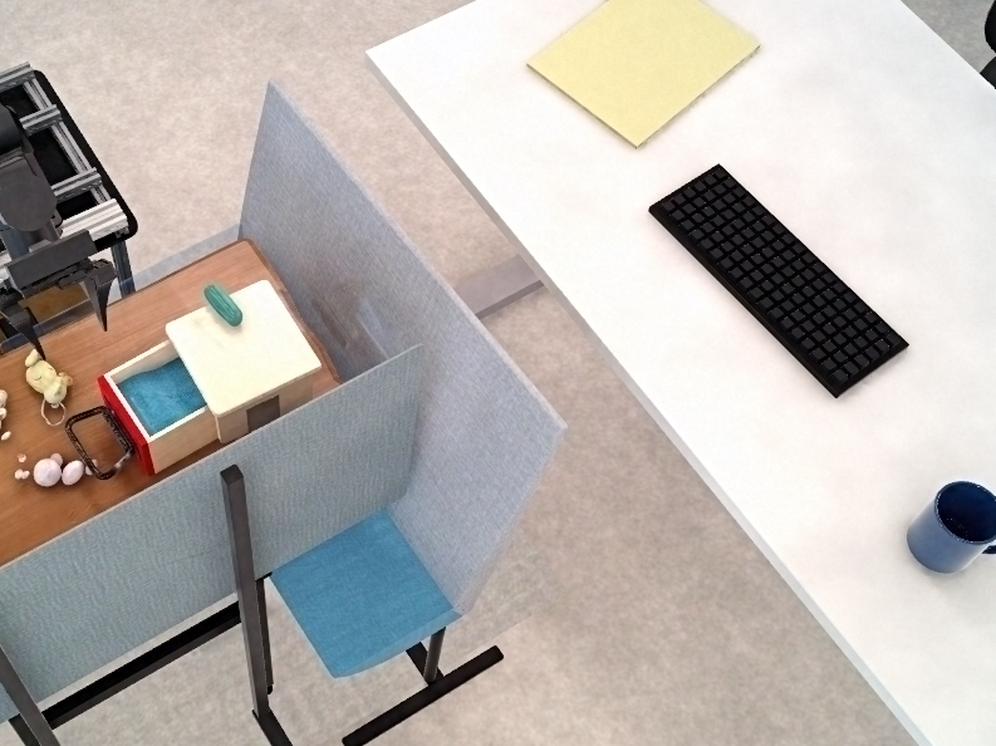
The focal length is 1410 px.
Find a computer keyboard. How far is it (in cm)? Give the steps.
Position in the image: (730, 225)
Edge pixels: (685, 184), (873, 372)
Size in the image = sqrt((873 - 685)^2 + (372 - 184)^2) = 266 px
Physical size: about 35.6 cm
Depth = focal length * physical size / size in the image = 1410 * 35.6 / 266 = 188.7 cm
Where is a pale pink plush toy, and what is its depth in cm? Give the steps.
Position in the image: (44, 476)
Edge pixels: (33, 469), (83, 469)
Size in the image = 83 - 33 = 50 px
Physical size: about 6.2 cm
Depth = focal length * physical size / size in the image = 1410 * 6.2 / 50 = 174.8 cm
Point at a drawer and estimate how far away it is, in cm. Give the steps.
Position in the image: (180, 442)
Edge pixels: (109, 371), (164, 468)
Size in the image = sqrt((164 - 109)^2 + (468 - 371)^2) = 112 px
Physical size: about 14.0 cm
Depth = focal length * physical size / size in the image = 1410 * 14.0 / 112 = 176.2 cm
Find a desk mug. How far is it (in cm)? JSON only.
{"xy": [956, 540], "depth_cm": 159.5}
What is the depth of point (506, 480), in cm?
171.2
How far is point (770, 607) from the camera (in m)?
2.415
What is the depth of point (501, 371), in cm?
163.1
